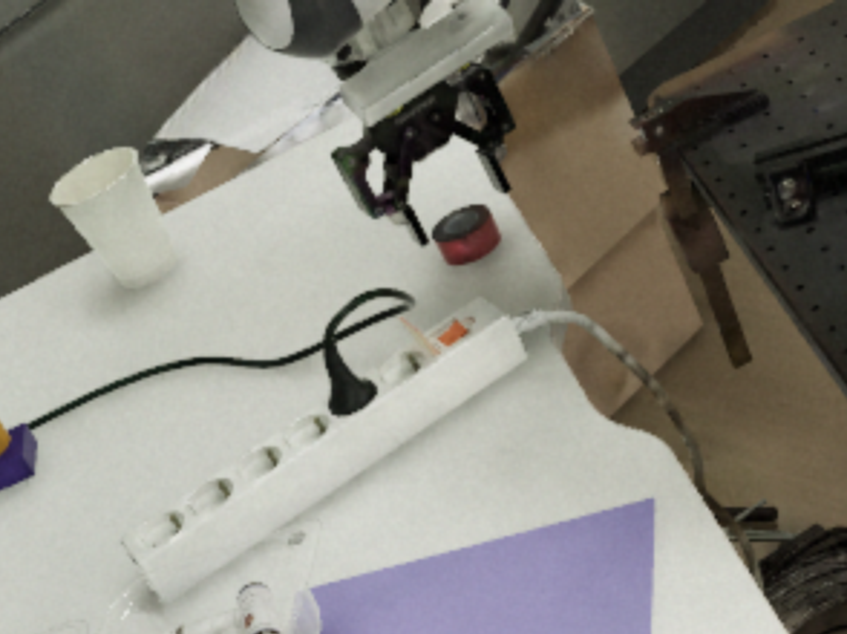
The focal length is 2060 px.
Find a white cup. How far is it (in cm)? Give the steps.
Position in the image: (125, 231)
Edges: (80, 162), (171, 267)
Size in pixels = sqrt((171 - 80)^2 + (267 - 162)^2) = 139 px
True size ≈ 13.0 cm
Depth = focal length * true size / size in pixels = 2060 * 13.0 / 139 = 192.7 cm
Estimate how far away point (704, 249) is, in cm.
163.5
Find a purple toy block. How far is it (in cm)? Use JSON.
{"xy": [24, 442], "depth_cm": 171.0}
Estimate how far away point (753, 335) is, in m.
2.753
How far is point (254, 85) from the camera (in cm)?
269.0
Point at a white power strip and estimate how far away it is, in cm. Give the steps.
Position in the image: (194, 523)
Edges: (135, 562), (502, 311)
Size in pixels = sqrt((502 - 135)^2 + (562 - 311)^2) = 445 px
True size ≈ 32.1 cm
Depth = focal length * true size / size in pixels = 2060 * 32.1 / 445 = 148.6 cm
